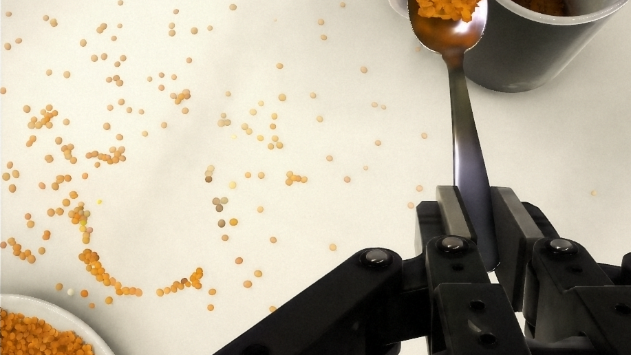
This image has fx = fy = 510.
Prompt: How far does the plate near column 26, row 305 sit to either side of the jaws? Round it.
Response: Left 23 cm

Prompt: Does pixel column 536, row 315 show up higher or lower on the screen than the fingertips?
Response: Lower

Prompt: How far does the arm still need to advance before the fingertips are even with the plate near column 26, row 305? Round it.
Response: 9 cm

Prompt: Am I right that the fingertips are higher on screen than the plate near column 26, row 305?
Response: Yes

